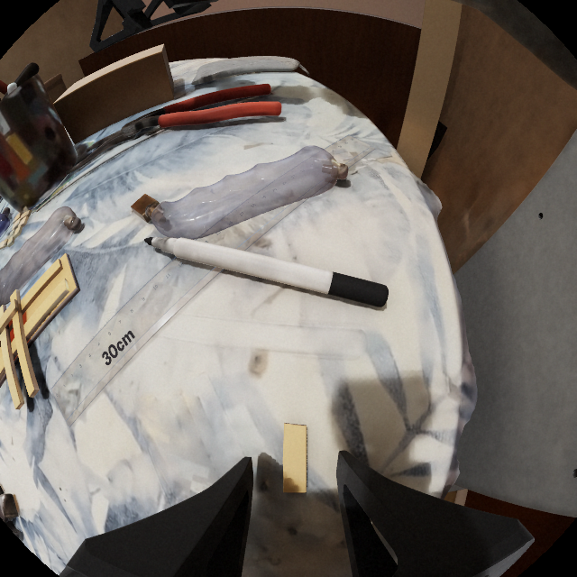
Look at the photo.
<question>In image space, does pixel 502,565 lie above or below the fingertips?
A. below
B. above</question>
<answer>A</answer>
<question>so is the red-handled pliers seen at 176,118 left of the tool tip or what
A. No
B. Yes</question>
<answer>B</answer>
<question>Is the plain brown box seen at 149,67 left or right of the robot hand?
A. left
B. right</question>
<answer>A</answer>
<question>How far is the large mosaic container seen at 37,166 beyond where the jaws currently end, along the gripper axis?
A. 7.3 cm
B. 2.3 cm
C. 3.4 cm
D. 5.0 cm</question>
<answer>A</answer>
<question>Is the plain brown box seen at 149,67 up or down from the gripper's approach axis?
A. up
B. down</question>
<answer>A</answer>
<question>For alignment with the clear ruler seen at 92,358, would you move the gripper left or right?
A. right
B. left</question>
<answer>B</answer>
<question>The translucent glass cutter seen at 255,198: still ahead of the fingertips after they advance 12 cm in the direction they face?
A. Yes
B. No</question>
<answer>B</answer>
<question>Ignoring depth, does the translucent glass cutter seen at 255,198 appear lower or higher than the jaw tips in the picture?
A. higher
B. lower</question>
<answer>A</answer>
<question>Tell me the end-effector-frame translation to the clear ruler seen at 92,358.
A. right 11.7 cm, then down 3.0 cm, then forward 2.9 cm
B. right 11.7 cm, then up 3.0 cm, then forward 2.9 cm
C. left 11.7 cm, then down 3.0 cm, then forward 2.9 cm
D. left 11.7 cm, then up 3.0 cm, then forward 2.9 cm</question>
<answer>D</answer>
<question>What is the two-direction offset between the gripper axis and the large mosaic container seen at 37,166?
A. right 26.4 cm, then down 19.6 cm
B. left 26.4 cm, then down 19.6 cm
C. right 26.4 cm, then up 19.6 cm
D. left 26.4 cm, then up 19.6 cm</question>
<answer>D</answer>
